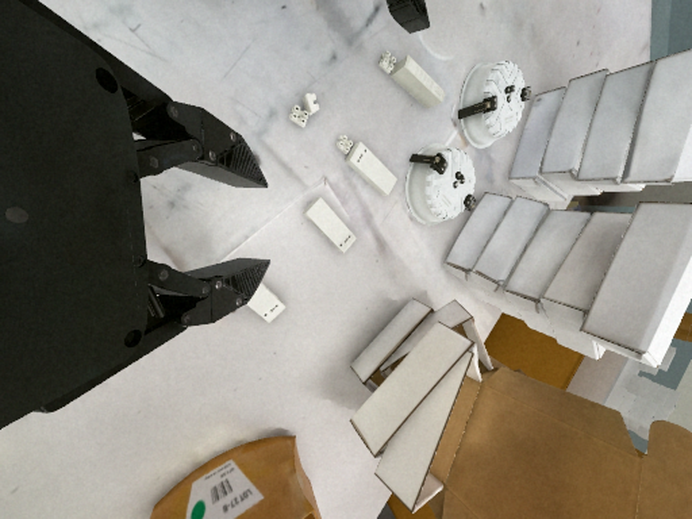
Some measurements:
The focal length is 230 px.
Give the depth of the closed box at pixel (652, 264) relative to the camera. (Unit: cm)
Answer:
30.4 centimeters.
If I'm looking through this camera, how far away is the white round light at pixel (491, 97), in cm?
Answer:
That's 42.7 centimeters.
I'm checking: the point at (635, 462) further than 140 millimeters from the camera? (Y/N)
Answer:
Y
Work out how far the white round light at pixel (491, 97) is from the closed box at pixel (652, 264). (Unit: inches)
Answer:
It's about 14.1 inches.
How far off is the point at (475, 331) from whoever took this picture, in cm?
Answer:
I'd estimate 43.5 centimeters.
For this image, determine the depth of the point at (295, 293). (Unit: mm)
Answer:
About 389 millimeters from the camera.
